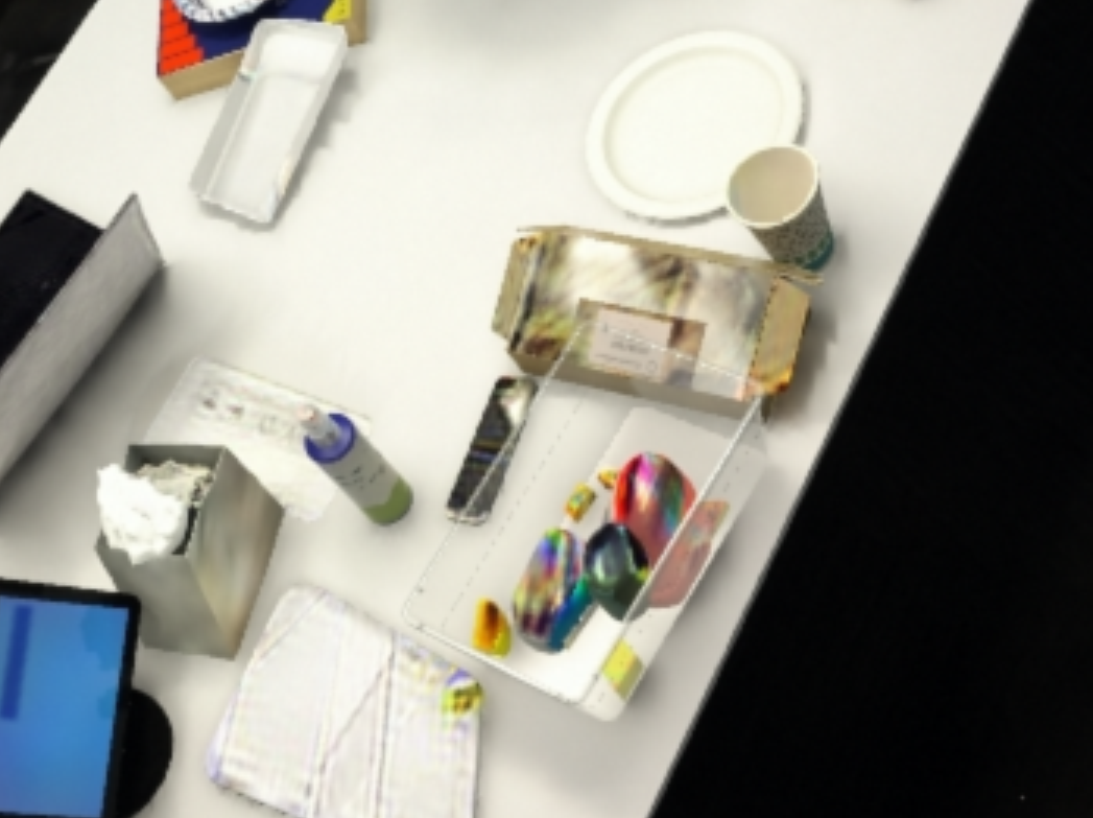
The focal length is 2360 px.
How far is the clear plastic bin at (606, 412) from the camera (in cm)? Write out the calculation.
Real size ≈ 33.2 cm
Edge pixels: (503, 673), (692, 357)
Apparent size = √((692 - 503)² + (673 - 357)²) = 368 px
Distance from the camera = focal length × real size / apparent size = 2360 × 33.2 / 368 = 212.9 cm
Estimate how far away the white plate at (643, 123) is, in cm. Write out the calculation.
Real size ≈ 22.2 cm
Edge pixels: (611, 198), (773, 44)
Apparent size = √((773 - 611)² + (198 - 44)²) = 224 px
Distance from the camera = focal length × real size / apparent size = 2360 × 22.2 / 224 = 233.9 cm
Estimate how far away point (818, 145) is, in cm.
226.9
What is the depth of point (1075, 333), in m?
2.878
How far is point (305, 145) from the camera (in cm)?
257.1
